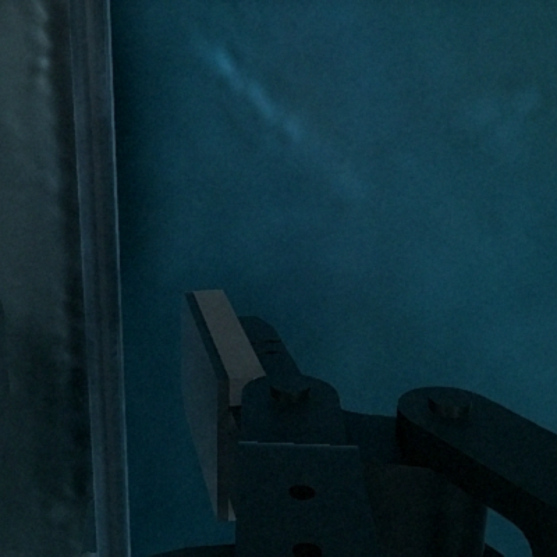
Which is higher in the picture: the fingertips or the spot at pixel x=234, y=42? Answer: the spot at pixel x=234, y=42
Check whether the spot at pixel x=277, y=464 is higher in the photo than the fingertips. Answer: no
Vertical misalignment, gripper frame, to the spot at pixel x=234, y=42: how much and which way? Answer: 0.049 metres up
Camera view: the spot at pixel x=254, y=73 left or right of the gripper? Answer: right
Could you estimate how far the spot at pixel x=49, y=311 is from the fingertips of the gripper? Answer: 0.029 metres
